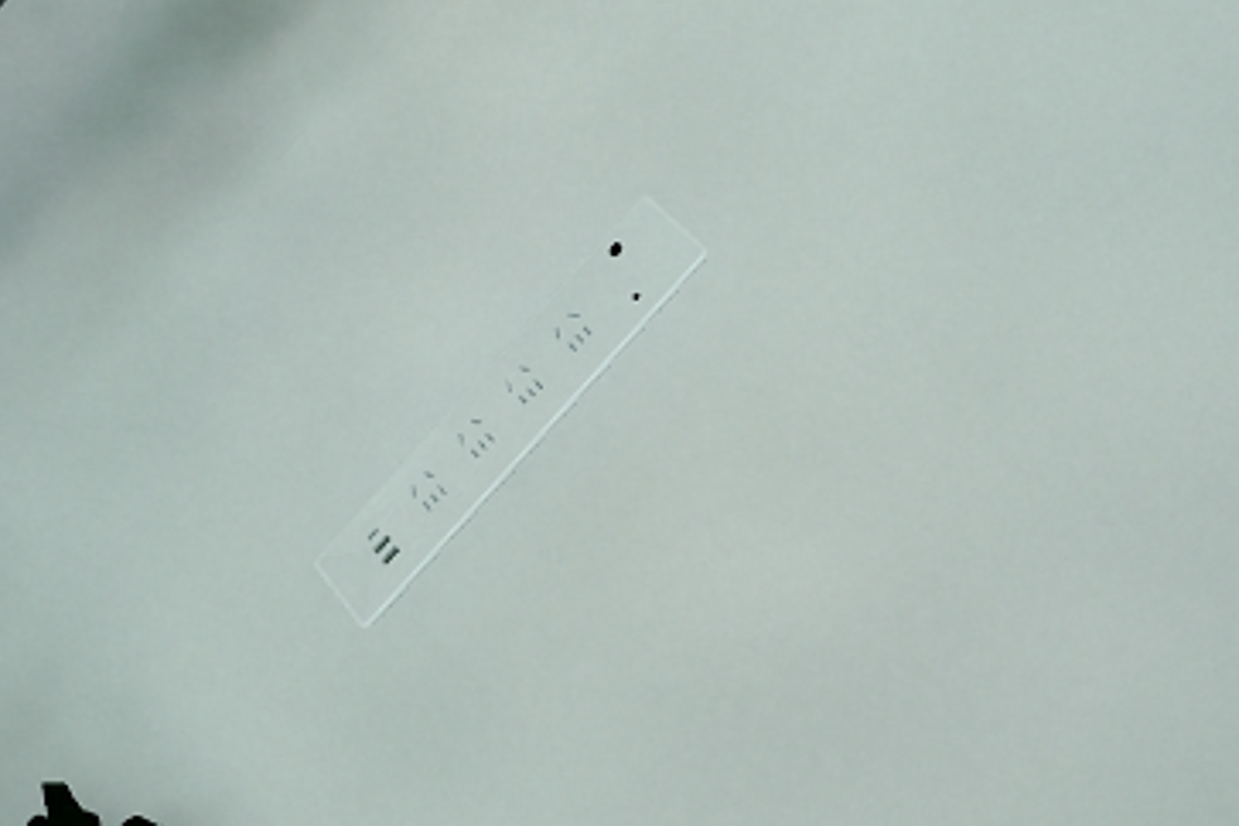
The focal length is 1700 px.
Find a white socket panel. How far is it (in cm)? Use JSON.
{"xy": [622, 285], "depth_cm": 96.8}
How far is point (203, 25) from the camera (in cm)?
120.5
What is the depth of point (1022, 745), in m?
0.79
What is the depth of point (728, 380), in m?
0.92
